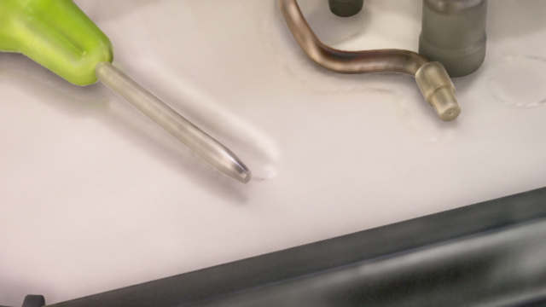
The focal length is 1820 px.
Question: Could you estimate how far the copper gas pipe at 415,66 is from the camera?
A. 95.0 centimeters
B. 49.4 centimeters
Answer: B

Question: Is the surface at 239,294 further away from the camera than the green screwdriver at 66,49?
A. No
B. Yes
Answer: A

Question: Quick check: how far is the copper gas pipe at 415,66 from the green screwdriver at 66,49?
A. 9.4 centimeters
B. 3.1 centimeters
C. 5.4 centimeters
D. 16.5 centimeters
Answer: A

Question: Which of these two is further from the camera: the surface at 462,282, the surface at 299,29?
A. the surface at 299,29
B. the surface at 462,282
Answer: A

Question: Tell me the distance between the camera and the surface at 159,298.
A. 42.3 centimeters
B. 78.0 centimeters
Answer: A

Question: What's the z-distance of the surface at 392,262 from the camera?
A. 42.9 centimeters
B. 79.8 centimeters
C. 23.1 centimeters
Answer: A

Question: Please determine how far apart the surface at 392,262 and the surface at 239,294 are.
A. 3.7 centimeters
B. 36.4 centimeters
C. 7.9 centimeters
D. 17.0 centimeters
Answer: A

Question: Along the viewing direction, how far away is the surface at 458,104?
A. 48.1 centimeters
B. 95.8 centimeters
C. 379.2 centimeters
D. 190.5 centimeters
Answer: A

